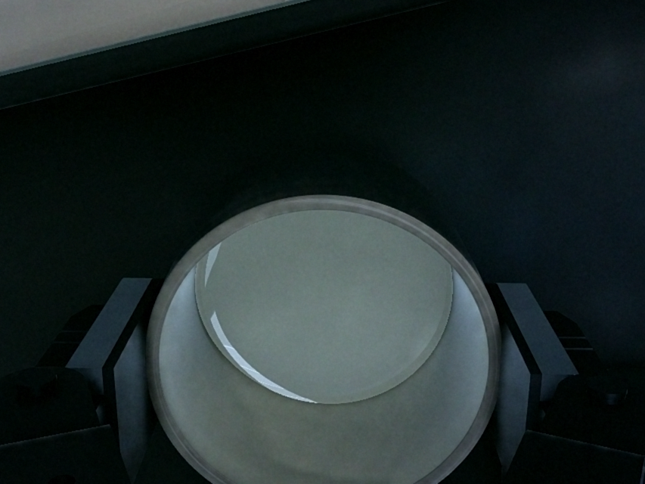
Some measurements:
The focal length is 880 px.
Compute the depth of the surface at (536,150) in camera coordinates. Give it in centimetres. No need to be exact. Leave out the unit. 19
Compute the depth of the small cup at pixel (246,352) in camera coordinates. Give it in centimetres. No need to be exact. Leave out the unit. 18
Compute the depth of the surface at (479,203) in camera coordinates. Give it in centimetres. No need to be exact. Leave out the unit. 20
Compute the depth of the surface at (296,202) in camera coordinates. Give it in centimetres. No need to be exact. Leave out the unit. 13
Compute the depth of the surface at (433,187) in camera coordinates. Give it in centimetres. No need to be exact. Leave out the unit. 20
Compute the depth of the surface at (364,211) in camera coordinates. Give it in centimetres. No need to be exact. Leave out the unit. 13
